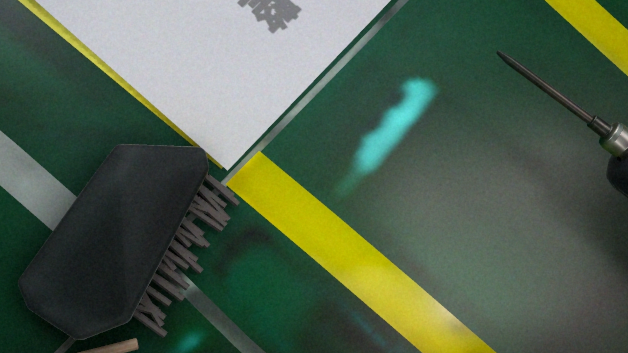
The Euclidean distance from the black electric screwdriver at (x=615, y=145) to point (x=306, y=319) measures 13.7 cm.
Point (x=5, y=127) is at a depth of 25.6 cm.
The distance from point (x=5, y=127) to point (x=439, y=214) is 17.2 cm.
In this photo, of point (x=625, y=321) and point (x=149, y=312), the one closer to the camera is point (x=149, y=312).
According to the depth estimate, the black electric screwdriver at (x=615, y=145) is 26.6 cm from the camera.
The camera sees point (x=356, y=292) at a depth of 26.8 cm.
